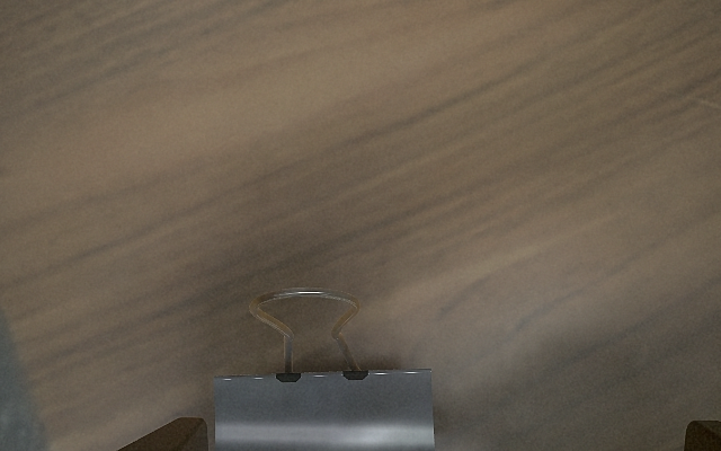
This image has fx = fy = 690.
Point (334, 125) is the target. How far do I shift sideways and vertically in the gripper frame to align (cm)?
left by 2.3, up by 4.3

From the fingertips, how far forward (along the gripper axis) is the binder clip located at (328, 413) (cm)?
4.9

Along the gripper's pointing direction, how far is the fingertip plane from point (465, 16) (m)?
0.119

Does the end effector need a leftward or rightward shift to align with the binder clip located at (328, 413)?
left

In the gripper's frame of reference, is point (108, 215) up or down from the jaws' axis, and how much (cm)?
up by 1.8

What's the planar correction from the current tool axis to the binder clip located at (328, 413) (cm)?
left by 2.1, down by 1.9

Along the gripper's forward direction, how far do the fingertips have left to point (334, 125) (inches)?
4.2

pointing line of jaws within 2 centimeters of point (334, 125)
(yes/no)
no

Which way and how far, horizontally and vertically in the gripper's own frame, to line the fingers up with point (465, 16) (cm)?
right by 1.7, up by 7.5

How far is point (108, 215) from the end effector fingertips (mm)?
132

